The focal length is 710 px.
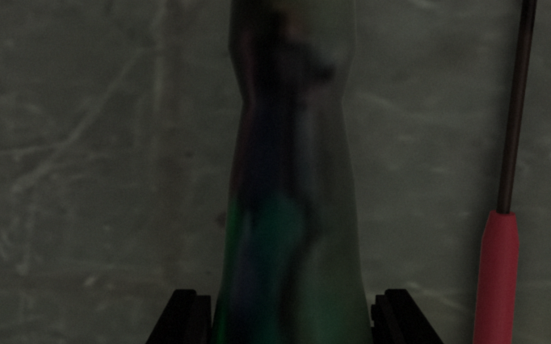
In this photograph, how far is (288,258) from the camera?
0.398ft

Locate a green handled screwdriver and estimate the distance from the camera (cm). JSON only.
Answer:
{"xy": [284, 241], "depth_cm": 12.1}

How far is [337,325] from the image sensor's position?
0.407 feet

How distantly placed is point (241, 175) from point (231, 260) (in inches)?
0.61

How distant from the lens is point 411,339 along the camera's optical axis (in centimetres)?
12.1

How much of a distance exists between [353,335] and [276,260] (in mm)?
20

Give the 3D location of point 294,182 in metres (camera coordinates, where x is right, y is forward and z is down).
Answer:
(0.003, 0.120, 0.002)

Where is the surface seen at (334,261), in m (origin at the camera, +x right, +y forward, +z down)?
(0.010, 0.124, 0.015)

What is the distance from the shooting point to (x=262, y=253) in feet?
0.402

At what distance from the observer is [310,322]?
12.2 cm

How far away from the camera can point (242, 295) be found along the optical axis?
125 millimetres

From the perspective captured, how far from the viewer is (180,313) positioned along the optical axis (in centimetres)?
13.1

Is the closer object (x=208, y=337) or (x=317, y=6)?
(x=317, y=6)

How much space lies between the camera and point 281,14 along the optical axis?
0.380 ft

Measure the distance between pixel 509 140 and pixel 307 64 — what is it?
76mm

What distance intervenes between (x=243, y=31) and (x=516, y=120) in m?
0.083
